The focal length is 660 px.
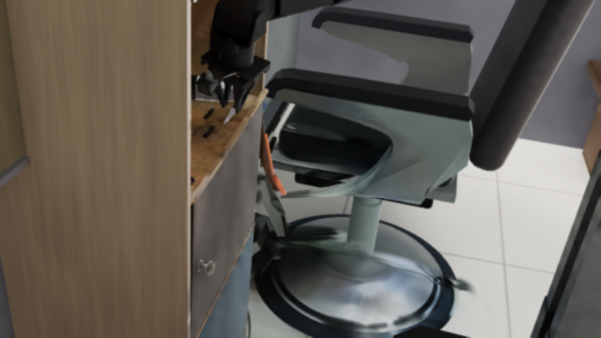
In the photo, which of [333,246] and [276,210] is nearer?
[276,210]

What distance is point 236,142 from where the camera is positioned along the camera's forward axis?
1112 mm

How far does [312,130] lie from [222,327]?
2.183 ft

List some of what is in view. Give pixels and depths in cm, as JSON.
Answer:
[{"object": "barber chair", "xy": [367, 270], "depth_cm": 210.1}]

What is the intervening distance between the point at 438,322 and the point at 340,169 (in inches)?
24.91

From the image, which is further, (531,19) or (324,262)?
(324,262)

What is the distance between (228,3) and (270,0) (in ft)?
0.25

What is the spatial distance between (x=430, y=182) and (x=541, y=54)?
0.39 meters

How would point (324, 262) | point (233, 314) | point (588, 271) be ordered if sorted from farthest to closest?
1. point (324, 262)
2. point (233, 314)
3. point (588, 271)

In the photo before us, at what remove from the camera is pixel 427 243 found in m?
2.42

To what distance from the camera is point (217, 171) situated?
3.387 ft

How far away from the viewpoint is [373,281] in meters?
2.07

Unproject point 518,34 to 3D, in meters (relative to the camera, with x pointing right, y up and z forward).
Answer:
(0.541, 0.334, 1.648)

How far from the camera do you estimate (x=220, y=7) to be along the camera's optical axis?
1040 mm

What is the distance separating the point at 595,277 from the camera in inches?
42.36

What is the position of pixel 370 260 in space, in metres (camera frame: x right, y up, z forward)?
(0.225, -0.295, 2.139)

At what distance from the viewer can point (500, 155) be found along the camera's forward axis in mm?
1657

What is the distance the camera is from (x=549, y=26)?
148.3 cm
